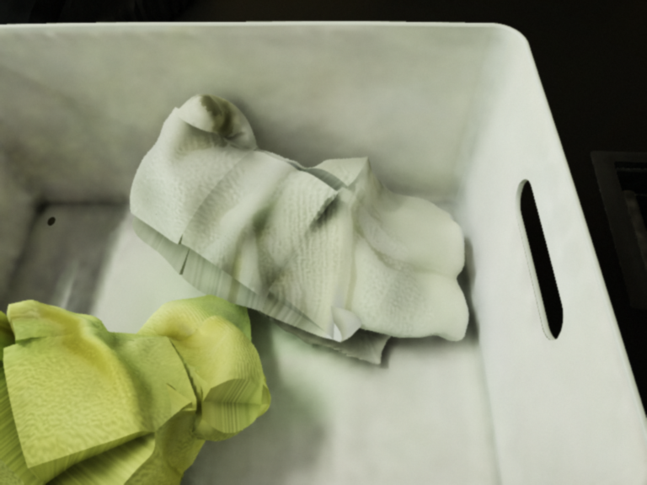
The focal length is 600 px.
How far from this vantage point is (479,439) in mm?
386

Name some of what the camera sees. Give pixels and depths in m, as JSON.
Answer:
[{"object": "light grey cloth", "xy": [205, 173], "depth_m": 0.388}]

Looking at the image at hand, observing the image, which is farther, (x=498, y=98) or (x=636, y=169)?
(x=636, y=169)

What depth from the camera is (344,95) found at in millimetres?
417

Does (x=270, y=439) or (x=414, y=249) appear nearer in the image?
(x=270, y=439)

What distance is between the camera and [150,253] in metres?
0.475

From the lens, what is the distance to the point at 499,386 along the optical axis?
1.250ft

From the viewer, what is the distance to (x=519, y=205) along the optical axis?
1.206ft

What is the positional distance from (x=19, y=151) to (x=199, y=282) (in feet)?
0.597

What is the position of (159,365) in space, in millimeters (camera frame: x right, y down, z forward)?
(-88, 66, 322)

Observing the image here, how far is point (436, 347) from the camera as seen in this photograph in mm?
424

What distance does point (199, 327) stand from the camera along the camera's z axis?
360 millimetres

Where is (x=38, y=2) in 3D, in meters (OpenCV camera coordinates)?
(-0.283, -0.238, 0.596)

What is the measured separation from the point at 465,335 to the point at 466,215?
97mm

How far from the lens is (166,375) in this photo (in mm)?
319

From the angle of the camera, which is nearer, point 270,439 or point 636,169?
point 270,439

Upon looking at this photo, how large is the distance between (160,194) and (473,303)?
234mm

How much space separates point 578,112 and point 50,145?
468 mm
